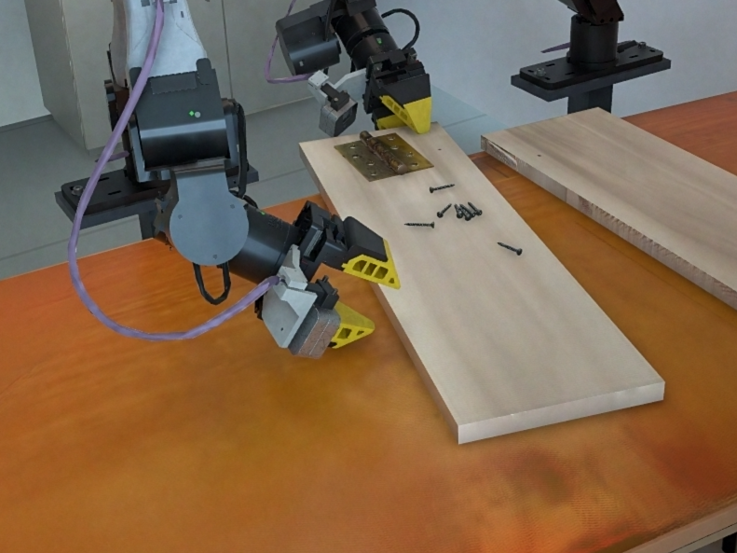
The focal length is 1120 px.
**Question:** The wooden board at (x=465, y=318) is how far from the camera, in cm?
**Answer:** 95.0 cm.

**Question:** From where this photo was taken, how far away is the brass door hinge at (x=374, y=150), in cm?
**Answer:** 124.2 cm.

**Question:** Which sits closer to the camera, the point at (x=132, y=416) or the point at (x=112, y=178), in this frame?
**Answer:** The point at (x=132, y=416).

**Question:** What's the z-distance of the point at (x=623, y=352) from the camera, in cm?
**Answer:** 89.6 cm.

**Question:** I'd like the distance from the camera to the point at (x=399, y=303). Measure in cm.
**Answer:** 97.5 cm.

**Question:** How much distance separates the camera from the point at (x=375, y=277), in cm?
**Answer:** 91.2 cm.

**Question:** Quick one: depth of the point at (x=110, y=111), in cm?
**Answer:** 115.0 cm.

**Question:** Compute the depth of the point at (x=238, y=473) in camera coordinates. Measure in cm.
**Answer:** 82.0 cm.

